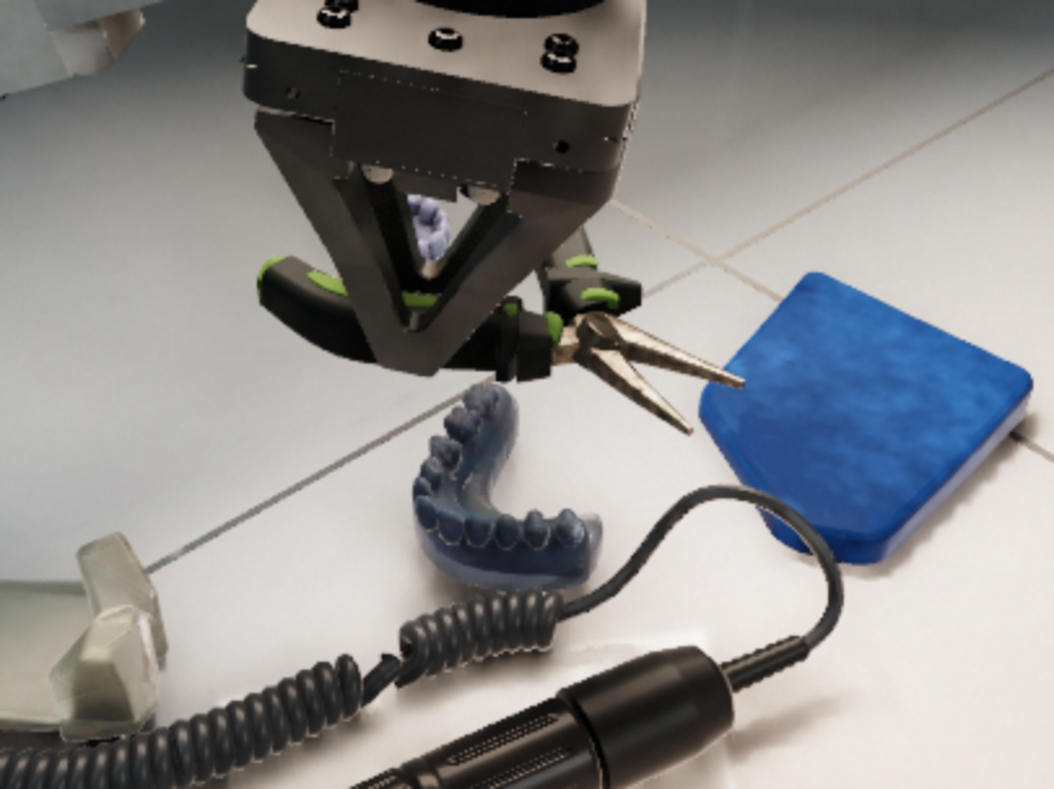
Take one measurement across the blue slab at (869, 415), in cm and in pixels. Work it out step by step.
Actual size: about 7.9 cm
Edges: (763, 321), (954, 490)
Size in the image = sqrt((954 - 763)^2 + (490 - 321)^2) = 255 px
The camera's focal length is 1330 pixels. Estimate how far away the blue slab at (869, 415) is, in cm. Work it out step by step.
Depth = focal length * actual size / size in the image = 1330 * 7.9 / 255 = 41.2 cm
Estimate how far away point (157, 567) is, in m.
0.359
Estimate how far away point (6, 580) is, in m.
0.349
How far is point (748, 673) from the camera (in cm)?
31.1
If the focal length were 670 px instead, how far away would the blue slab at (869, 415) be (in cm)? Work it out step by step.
Depth = focal length * actual size / size in the image = 670 * 7.9 / 255 = 20.8 cm
